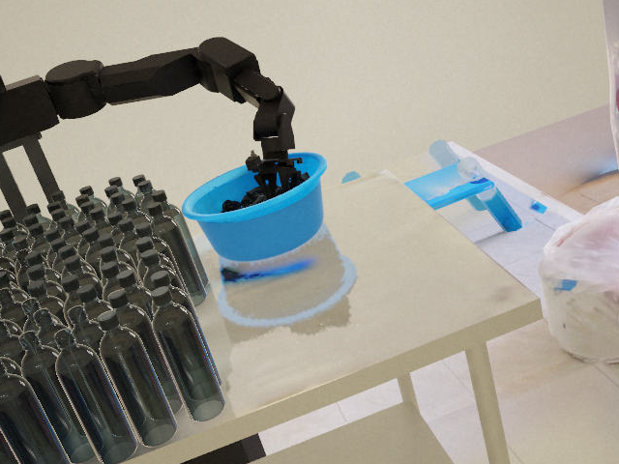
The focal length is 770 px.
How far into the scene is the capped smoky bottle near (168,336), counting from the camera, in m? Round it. ~1.1 m
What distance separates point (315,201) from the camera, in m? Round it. ~1.7 m
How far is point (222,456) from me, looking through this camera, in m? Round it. ~2.2 m
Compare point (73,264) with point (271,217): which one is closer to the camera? point (73,264)
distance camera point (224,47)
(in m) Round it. ~1.8 m
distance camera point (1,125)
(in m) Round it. ~1.8 m
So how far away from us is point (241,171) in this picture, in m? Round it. ~1.9 m
